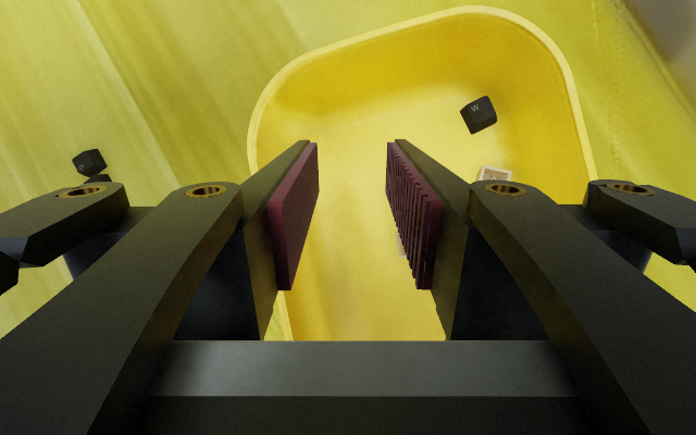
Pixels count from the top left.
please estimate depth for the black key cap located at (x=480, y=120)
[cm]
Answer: Around 18.9 cm.
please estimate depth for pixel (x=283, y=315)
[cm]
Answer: Around 15.7 cm.
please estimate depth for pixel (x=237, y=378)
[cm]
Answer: Around 2.3 cm.
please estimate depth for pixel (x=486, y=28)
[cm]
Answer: Around 15.1 cm.
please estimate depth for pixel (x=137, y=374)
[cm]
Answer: Around 2.0 cm.
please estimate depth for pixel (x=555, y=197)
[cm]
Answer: Around 16.1 cm.
